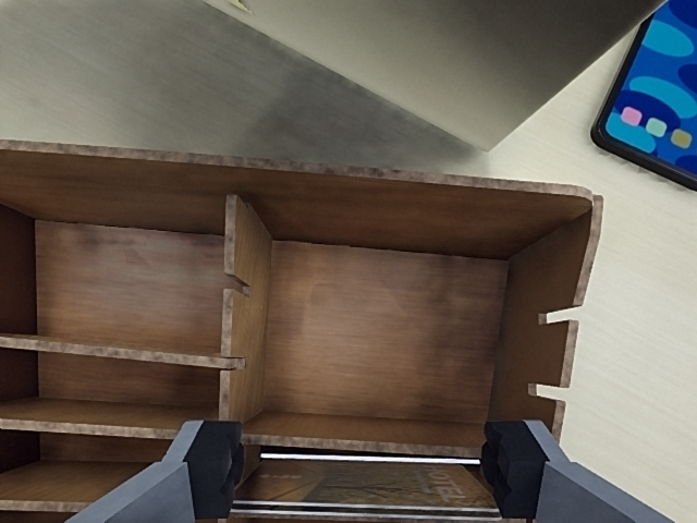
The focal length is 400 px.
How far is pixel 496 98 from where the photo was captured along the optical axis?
110 millimetres

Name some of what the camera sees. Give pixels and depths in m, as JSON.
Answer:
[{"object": "card", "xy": [330, 477], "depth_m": 0.147}]

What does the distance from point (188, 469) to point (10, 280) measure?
12.0 centimetres

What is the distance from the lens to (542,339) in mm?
129

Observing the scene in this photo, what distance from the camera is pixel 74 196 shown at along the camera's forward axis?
0.434 feet

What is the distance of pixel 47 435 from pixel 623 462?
284mm

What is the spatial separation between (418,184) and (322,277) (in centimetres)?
7.3

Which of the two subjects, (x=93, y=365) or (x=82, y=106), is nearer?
(x=93, y=365)

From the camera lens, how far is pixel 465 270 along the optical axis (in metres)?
0.16

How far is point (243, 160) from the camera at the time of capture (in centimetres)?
10.0

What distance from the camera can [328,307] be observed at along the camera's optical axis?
0.16 m

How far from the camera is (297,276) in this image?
163 millimetres

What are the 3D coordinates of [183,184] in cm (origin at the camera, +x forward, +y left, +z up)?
(11.4, 4.8, 2.2)

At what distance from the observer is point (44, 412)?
139 millimetres

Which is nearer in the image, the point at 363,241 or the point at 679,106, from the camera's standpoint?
the point at 363,241

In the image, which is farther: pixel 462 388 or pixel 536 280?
pixel 462 388

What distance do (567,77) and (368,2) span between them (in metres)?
0.05

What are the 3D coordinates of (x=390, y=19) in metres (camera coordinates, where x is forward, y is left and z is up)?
(0.092, -0.010, 0.056)
